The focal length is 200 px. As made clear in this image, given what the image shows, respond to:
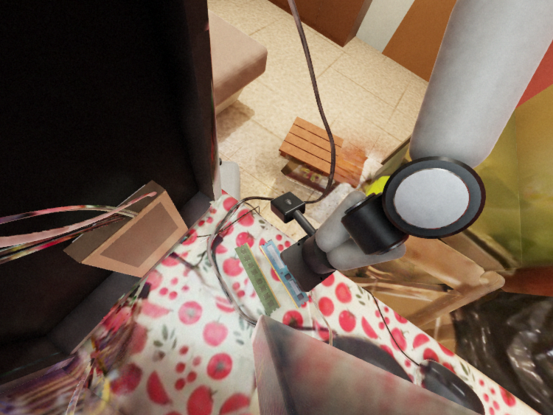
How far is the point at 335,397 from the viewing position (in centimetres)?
8.6

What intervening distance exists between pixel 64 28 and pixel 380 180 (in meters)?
1.469

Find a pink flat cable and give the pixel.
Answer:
[0,241]

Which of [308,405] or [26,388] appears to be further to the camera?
[26,388]

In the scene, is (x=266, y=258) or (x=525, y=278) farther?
(x=525, y=278)

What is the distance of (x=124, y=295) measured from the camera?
0.303m

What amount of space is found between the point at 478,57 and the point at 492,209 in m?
0.813

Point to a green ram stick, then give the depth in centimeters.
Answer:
[259,278], 36.5 centimeters

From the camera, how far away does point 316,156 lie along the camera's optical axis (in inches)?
57.93

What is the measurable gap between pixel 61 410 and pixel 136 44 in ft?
1.220

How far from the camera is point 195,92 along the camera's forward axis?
0.616 feet

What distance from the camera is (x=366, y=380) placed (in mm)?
127

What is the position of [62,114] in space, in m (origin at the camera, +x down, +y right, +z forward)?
(-0.066, -0.151, 0.142)

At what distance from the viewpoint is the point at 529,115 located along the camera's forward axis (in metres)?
0.945

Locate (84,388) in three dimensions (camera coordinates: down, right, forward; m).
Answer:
(0.236, -0.250, 0.260)

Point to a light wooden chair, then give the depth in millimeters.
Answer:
[454,275], 507 millimeters

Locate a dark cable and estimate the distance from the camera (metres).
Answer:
(332, 152), 0.407 metres

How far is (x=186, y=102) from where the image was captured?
206 mm

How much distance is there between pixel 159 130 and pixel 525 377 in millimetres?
869

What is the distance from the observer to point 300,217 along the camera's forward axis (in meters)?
0.294

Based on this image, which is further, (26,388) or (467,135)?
(26,388)
